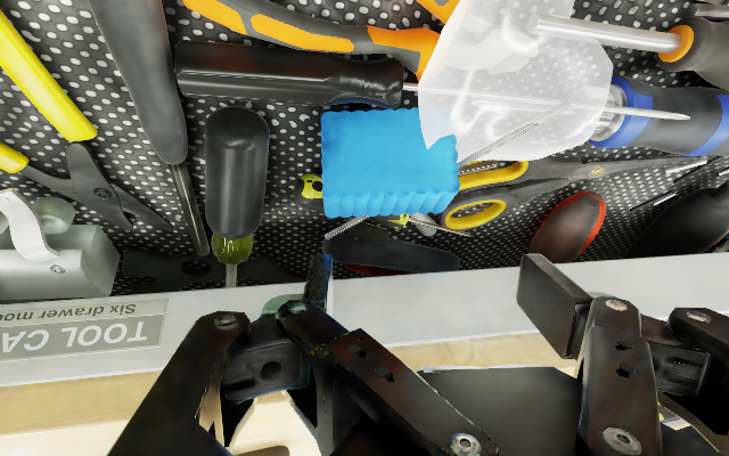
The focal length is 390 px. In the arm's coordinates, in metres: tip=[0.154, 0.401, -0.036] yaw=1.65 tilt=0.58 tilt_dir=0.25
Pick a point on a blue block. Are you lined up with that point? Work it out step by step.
Blue block: at (396, 161)
Where the gripper would land: (403, 203)
Offset right in the image ≈ -0.002 m
Offset up in the image ≈ 0.016 m
Image right, in the arm's axes = (cos(yaw), sin(yaw)) = (cos(1.65), sin(1.65)) = (-0.079, 0.997)
Image up, in the arm's axes = (-sin(yaw), cos(yaw)) = (-0.997, -0.079)
Move = offset right · image right + offset up · image up = -0.002 · (-0.079, 0.997) + 0.016 · (-0.997, -0.079) = (-0.016, -0.003) m
Goal = tip + move = (0.154, 0.401) + (-0.016, -0.003) = (0.138, 0.398) m
Distance to move = √((-0.016)² + (-0.003)²) = 0.016 m
Lined up (within 0.02 m)? 0.016 < 0.02, so yes
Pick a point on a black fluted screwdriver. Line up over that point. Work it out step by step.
Black fluted screwdriver: at (285, 70)
Where the gripper would land: (403, 203)
Offset right in the image ≈ -0.048 m
Offset up in the image ≈ 0.052 m
Image right, in the arm's axes = (cos(yaw), sin(yaw)) = (cos(1.65), sin(1.65)) = (-0.079, 0.997)
Image up, in the arm's axes = (-sin(yaw), cos(yaw)) = (-0.997, -0.079)
Move = offset right · image right + offset up · image up = -0.048 · (-0.079, 0.997) + 0.052 · (-0.997, -0.079) = (-0.048, -0.052) m
Goal = tip + move = (0.154, 0.401) + (-0.048, -0.052) = (0.106, 0.349) m
Distance to move = √((-0.048)² + (-0.052)²) = 0.071 m
Lined up to begin with (within 0.02 m)? 0.071 ≥ 0.02, so no
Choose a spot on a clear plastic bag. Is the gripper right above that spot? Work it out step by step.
Clear plastic bag: at (500, 86)
Where the gripper would land: (403, 203)
Offset right in the image ≈ 0.045 m
Offset up in the image ≈ 0.043 m
Image right, in the arm's axes = (cos(yaw), sin(yaw)) = (cos(1.65), sin(1.65)) = (-0.079, 0.997)
Image up, in the arm's axes = (-sin(yaw), cos(yaw)) = (-0.997, -0.079)
Move = offset right · image right + offset up · image up = 0.045 · (-0.079, 0.997) + 0.043 · (-0.997, -0.079) = (-0.046, 0.041) m
Goal = tip + move = (0.154, 0.401) + (-0.046, 0.041) = (0.108, 0.442) m
Distance to move = √((-0.046)² + 0.041²) = 0.062 m
Lined up (within 0.02 m)? 0.062 ≥ 0.02, so no
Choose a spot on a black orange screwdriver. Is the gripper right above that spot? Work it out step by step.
Black orange screwdriver: at (698, 35)
Where the gripper would land: (403, 203)
Offset right in the image ≈ 0.131 m
Offset up in the image ≈ 0.061 m
Image right, in the arm's axes = (cos(yaw), sin(yaw)) = (cos(1.65), sin(1.65)) = (-0.079, 0.997)
Image up, in the arm's axes = (-sin(yaw), cos(yaw)) = (-0.997, -0.079)
Move = offset right · image right + offset up · image up = 0.131 · (-0.079, 0.997) + 0.061 · (-0.997, -0.079) = (-0.071, 0.126) m
Goal = tip + move = (0.154, 0.401) + (-0.071, 0.126) = (0.083, 0.527) m
Distance to move = √((-0.071)² + 0.126²) = 0.145 m
Lined up (within 0.02 m)? 0.145 ≥ 0.02, so no
